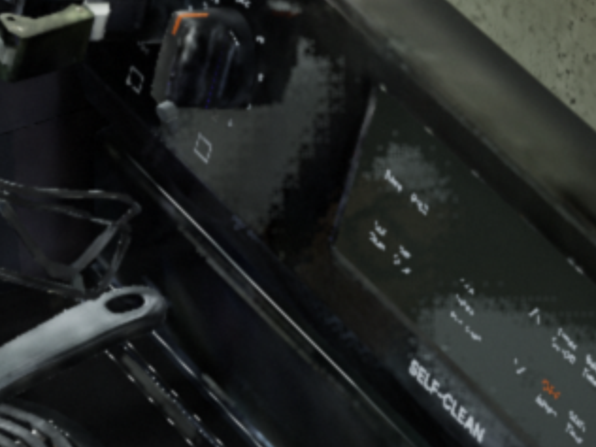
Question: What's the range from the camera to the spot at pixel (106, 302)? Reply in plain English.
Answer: It's about 235 cm away.

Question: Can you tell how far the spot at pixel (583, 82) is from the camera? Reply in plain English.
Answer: Looks like 229 cm.

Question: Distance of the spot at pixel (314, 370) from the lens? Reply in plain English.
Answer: It's roughly 233 cm from the lens.

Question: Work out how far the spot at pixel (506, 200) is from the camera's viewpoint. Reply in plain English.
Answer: It's about 214 cm away.

